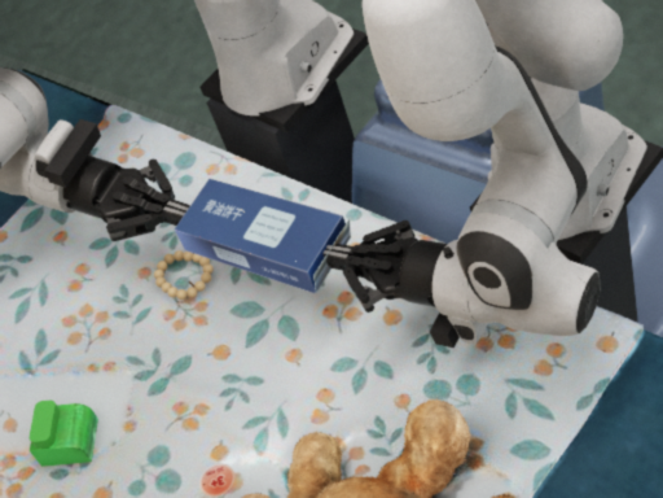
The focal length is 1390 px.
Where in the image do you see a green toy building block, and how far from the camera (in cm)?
[61,428], 173.3 cm

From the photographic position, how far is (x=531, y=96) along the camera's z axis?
1.409 m

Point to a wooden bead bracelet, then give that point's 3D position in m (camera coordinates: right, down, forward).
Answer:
(189, 293), at (-0.190, 0.060, 1.857)

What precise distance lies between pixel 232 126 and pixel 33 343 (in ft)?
1.504

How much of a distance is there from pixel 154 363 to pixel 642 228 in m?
0.917

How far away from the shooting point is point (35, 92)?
1.785 metres

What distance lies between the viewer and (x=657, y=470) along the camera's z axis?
1.562 m

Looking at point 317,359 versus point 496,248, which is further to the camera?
point 317,359

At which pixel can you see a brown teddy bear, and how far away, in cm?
(444,448), 155.3 cm

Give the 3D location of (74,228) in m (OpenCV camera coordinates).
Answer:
(-0.370, -0.029, 1.995)

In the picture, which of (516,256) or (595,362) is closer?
(516,256)

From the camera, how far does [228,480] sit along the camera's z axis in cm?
159.5

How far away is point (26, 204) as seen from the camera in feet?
6.718

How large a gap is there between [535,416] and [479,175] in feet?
1.430

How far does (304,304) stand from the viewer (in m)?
1.817

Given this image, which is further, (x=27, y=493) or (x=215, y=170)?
(x=215, y=170)

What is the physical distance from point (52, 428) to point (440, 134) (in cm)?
69.7

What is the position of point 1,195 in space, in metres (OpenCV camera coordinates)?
(-0.493, -0.080, 2.074)

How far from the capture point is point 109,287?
75.27 inches

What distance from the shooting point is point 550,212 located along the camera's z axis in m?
1.459
